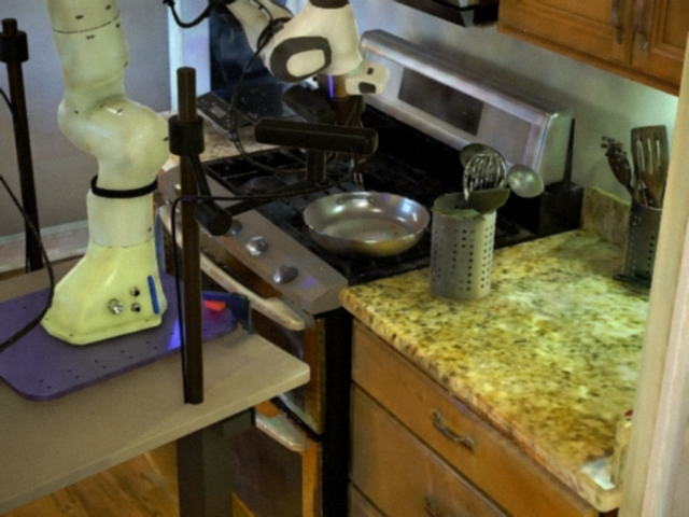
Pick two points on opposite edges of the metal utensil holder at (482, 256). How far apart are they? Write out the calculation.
Physical span ≈ 12.0 cm
Opposite edges: (430, 253), (492, 256)
Span in pixels = √((492 - 430)² + (256 - 253)²) = 62 px
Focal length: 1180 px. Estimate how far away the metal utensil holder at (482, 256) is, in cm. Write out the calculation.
Depth = focal length · physical span / span in pixels = 1180 · 12.0 / 62 = 228.4 cm
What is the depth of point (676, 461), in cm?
163.4
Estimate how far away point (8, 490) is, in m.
1.66
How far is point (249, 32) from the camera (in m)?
2.13
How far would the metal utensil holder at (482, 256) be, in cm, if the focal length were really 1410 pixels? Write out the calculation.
Depth = focal length · physical span / span in pixels = 1410 · 12.0 / 62 = 272.9 cm
